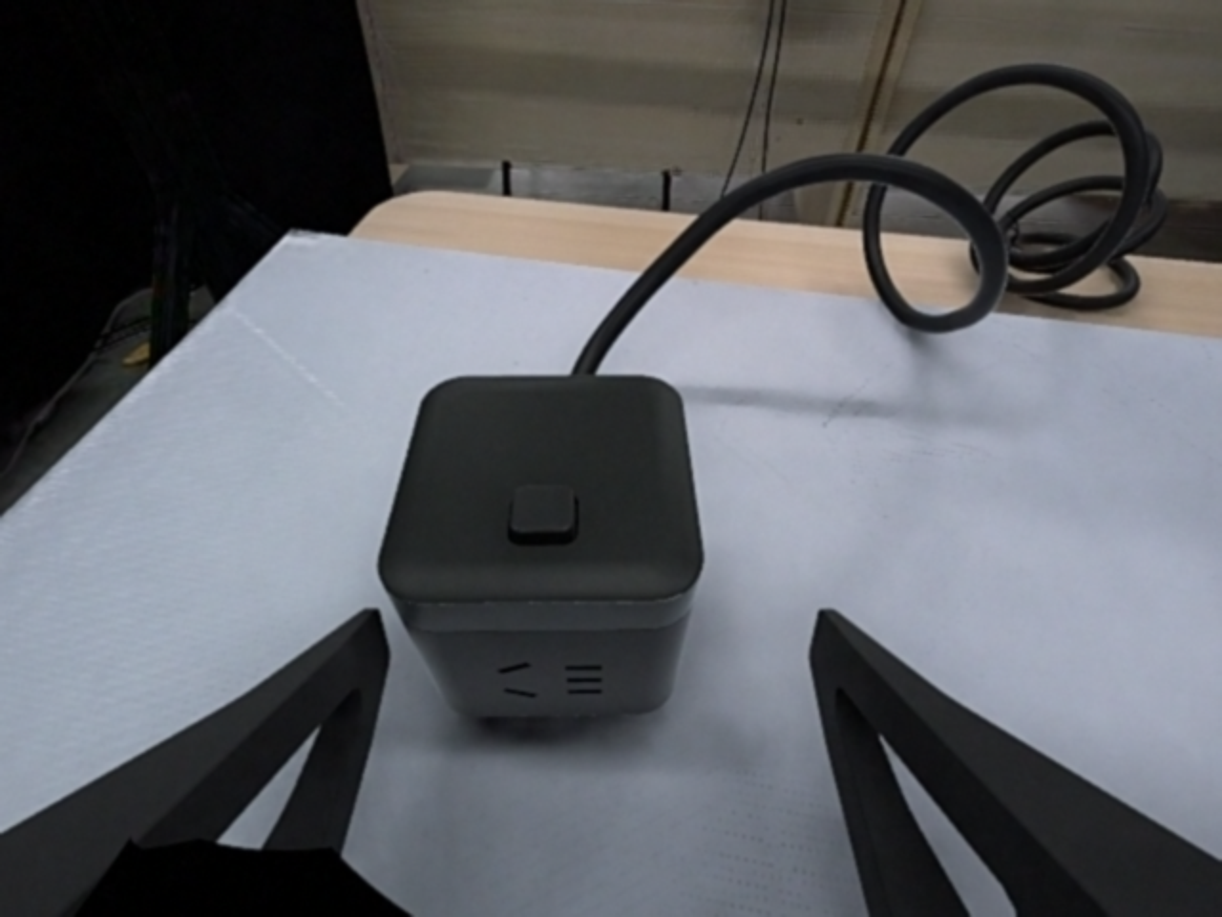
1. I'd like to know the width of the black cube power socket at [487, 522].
Close to 5.9 centimetres.
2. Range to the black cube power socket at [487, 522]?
Looks like 11.8 centimetres.
